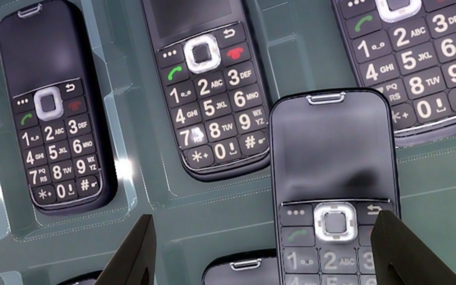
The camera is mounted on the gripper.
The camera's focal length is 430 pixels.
Q: Left or right: where is the black keypad phone seen at (x=200, y=108) relative to the jaws?
A: Left
Q: What's the sideways correction so the jaws line up with the spot at pixel (x=110, y=160)? (in meters)
A: 0.076 metres to the left
Q: The spot at pixel (x=58, y=176): nearer than 0.23 metres to the end effector's fingertips?
A: Yep
Q: Left of the end effector or right of it, where's the spot at pixel (x=437, y=35)?
A: Right
